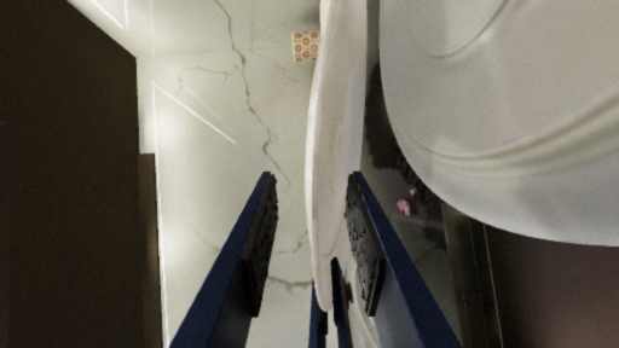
Query: Do you need to move left to be aligned with the spot at (441, 145)? Reply YES or NO.
Result: NO
Query: Where does the spot at (472, 172) sit, left or right, with respect to the gripper?
Result: My answer: right.
Query: What is the separation between the fingertips and the spot at (466, 94)? I need it in millimeters.
Result: 104 mm from the fingertips.
Query: Along the line the hand is pointing, how far ahead of the fingertips does the spot at (441, 145) lie? I need it in millimeters.
Result: Close to 51 mm.
Query: What's the forward offset of the spot at (472, 172) from the fingertips along the tool axis? I need it in millimeters.
Result: About 25 mm along the axis.
